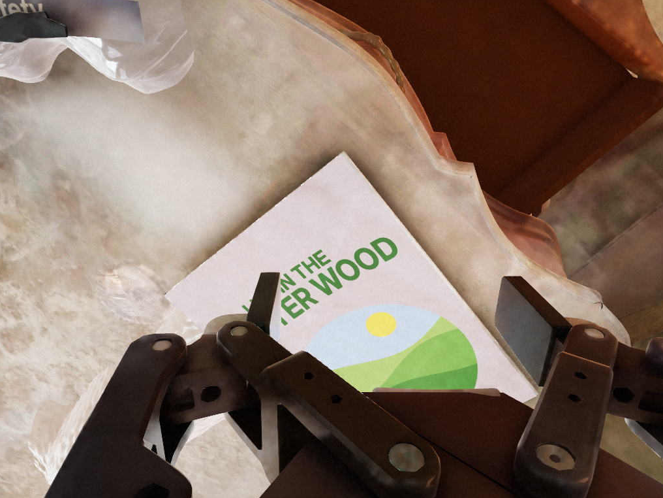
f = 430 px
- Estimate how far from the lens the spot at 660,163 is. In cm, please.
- 65.0 cm.
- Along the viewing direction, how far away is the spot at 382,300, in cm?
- 28.4 cm.
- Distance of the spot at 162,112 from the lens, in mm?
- 265 mm.
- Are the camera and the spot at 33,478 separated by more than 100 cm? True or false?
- False.
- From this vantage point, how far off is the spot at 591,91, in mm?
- 423 mm.
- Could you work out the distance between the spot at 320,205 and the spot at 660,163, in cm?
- 64.4 cm.
